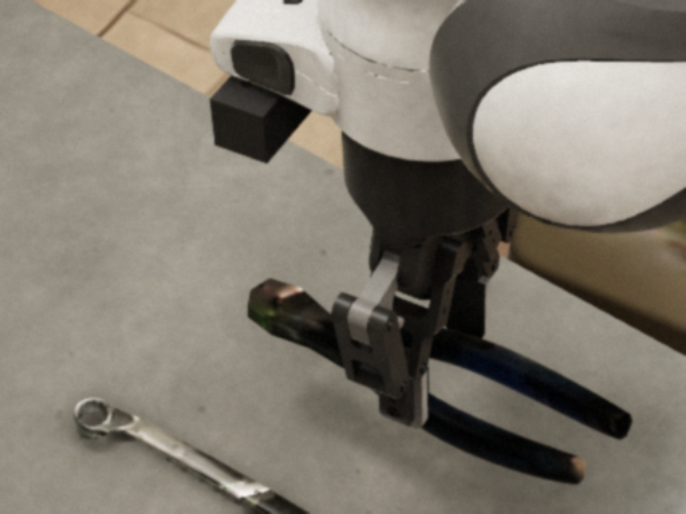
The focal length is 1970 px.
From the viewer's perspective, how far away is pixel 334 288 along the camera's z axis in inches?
40.59

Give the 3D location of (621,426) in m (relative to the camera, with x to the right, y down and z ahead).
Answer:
(0.126, 0.077, 0.893)

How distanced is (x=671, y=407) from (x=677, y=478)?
43 millimetres

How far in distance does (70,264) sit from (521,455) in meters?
0.283

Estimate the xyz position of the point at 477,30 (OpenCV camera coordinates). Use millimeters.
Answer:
(42, -70, 611)

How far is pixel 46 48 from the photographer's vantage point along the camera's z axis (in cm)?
113.4

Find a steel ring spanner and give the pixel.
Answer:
(181, 451)

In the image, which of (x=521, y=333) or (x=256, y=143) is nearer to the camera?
(x=256, y=143)

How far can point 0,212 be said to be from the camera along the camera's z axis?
1.053 metres

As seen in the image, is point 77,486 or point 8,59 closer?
point 77,486

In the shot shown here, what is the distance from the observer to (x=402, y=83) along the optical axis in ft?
2.405

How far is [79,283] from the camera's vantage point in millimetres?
1024

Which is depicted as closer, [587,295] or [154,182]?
[154,182]

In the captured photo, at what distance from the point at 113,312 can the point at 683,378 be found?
0.293 meters

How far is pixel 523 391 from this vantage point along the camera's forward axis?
0.912 m

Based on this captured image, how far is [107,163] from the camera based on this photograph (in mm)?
1080

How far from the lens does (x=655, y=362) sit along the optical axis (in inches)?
39.71

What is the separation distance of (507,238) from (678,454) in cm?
15.7
